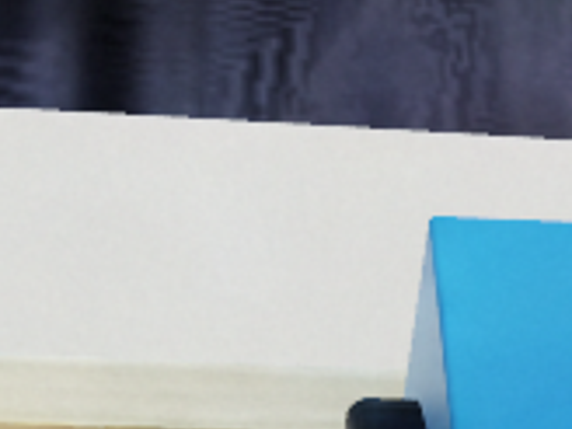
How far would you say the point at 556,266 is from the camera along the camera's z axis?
160mm

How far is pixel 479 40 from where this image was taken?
1.42m

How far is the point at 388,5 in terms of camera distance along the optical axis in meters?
1.43

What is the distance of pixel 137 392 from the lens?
20.3cm

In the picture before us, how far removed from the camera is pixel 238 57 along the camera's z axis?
54.86 inches

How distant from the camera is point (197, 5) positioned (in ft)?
4.66
